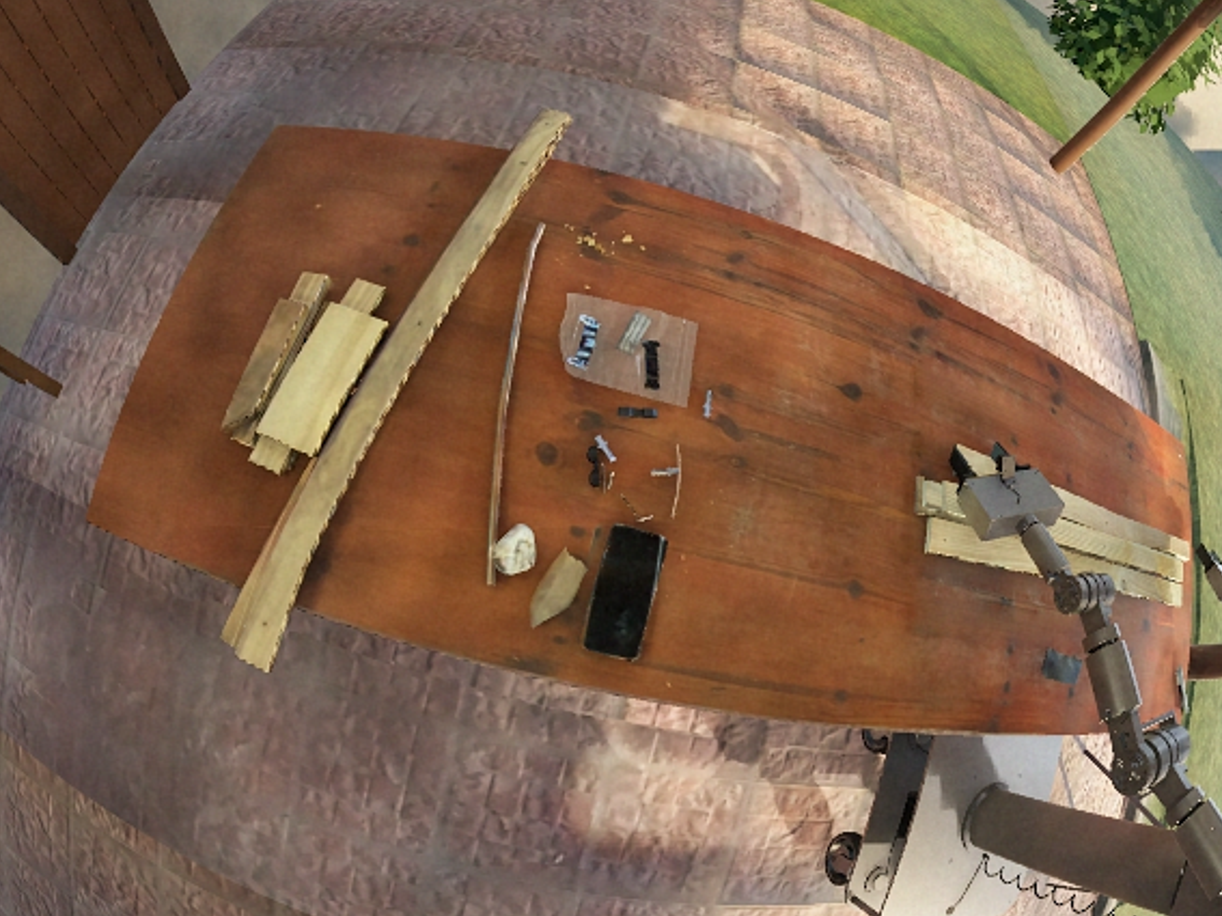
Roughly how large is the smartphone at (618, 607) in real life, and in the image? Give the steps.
Actual size ≈ 15.4 cm
Opposite edges: (605, 655), (641, 530)
Size in pixels = sqrt((641 - 605)^2 + (655 - 530)^2) = 130 px
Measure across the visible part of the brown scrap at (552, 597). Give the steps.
Actual size ≈ 8.5 cm
Opposite edges: (540, 622), (573, 557)
Size in pixels = sqrt((573 - 540)^2 + (622 - 557)^2) = 73 px
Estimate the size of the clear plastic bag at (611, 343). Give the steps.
Actual size ≈ 18.0 cm
Opposite edges: (560, 331), (691, 363)
Size in pixels = sqrt((691 - 560)^2 + (363 - 331)^2) = 135 px
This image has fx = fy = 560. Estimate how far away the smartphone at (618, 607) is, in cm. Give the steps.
Depth = focal length * actual size / size in pixels = 560 * 15.4 / 130 = 66.3 cm
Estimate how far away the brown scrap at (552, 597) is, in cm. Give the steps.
Depth = focal length * actual size / size in pixels = 560 * 8.5 / 73 = 65.2 cm
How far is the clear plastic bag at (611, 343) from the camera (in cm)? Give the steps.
Depth = focal length * actual size / size in pixels = 560 * 18.0 / 135 = 74.7 cm
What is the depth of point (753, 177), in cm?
179.4
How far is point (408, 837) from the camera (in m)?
1.20
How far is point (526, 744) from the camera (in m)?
1.29
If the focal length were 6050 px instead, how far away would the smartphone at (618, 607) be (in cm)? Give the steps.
Depth = focal length * actual size / size in pixels = 6050 * 15.4 / 130 = 716.7 cm
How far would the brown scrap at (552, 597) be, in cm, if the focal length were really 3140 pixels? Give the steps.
Depth = focal length * actual size / size in pixels = 3140 * 8.5 / 73 = 365.6 cm
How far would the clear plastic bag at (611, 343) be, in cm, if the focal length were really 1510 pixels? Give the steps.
Depth = focal length * actual size / size in pixels = 1510 * 18.0 / 135 = 201.3 cm
